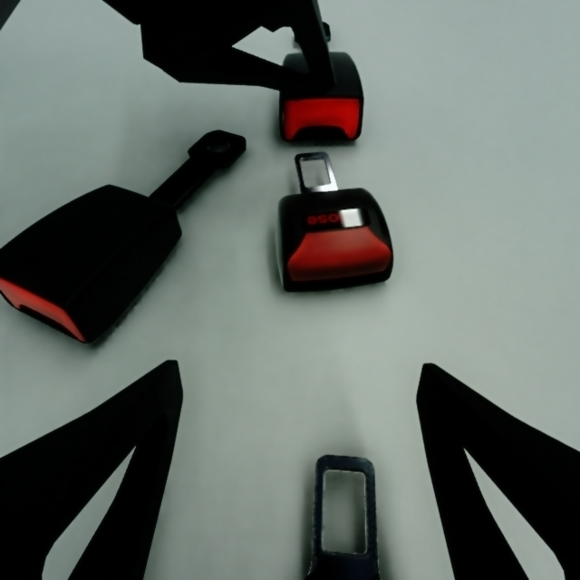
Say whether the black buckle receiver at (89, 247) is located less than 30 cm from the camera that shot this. Yes.
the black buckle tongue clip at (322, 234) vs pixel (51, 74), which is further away Pixel (51, 74).
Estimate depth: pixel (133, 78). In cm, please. Around 31.3 cm.
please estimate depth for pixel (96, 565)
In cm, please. Around 8.7 cm.
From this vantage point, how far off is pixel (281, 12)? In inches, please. Around 5.6 in.
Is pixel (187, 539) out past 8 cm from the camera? Yes.
